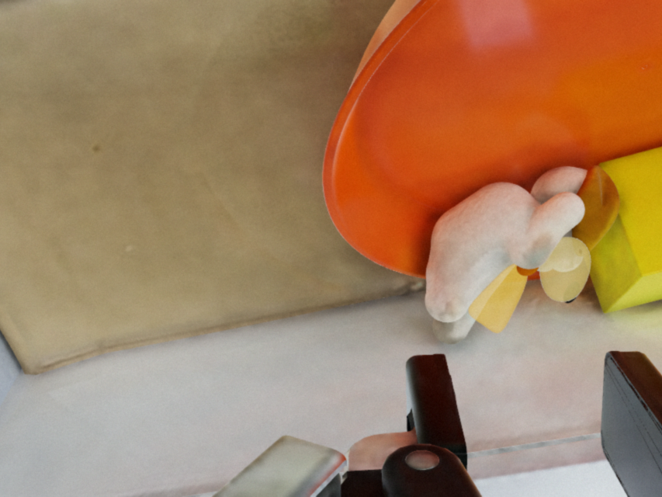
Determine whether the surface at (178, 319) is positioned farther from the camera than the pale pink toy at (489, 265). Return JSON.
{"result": true}

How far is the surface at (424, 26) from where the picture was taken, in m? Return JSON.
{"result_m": 0.19}

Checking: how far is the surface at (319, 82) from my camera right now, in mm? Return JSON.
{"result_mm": 259}

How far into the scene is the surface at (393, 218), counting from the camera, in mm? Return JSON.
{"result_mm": 257}

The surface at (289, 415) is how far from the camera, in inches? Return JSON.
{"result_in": 10}

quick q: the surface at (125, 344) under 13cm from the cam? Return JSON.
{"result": false}

